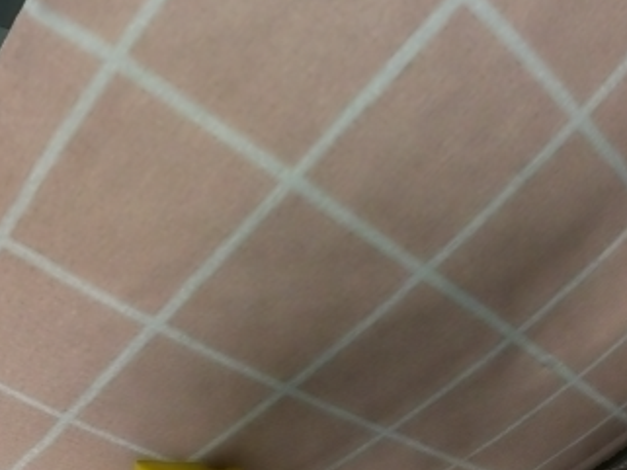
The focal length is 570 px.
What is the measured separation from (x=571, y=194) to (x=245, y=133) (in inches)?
2.91

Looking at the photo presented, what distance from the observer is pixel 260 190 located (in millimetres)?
108

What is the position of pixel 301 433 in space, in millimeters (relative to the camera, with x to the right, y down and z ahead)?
(-2, 57, 156)

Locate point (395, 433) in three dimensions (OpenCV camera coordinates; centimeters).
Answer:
(2.5, 5.9, 16.3)

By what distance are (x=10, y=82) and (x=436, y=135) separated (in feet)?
0.260

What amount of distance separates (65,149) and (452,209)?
0.078 meters

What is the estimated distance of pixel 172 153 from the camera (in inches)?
3.95

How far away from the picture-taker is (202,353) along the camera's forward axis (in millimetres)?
132

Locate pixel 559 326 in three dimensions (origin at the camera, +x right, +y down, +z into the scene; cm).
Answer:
(6.8, 2.6, 14.6)

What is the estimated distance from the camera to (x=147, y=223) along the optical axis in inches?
4.26

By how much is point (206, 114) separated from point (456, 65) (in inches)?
1.82

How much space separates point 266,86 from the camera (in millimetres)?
96

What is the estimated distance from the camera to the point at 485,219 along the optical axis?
0.120 m

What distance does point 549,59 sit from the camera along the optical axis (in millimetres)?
100

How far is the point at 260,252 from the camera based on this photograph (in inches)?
4.57

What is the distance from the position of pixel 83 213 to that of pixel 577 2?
0.342 ft

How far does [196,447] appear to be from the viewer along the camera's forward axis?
0.507 ft

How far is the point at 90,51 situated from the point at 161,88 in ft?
0.046
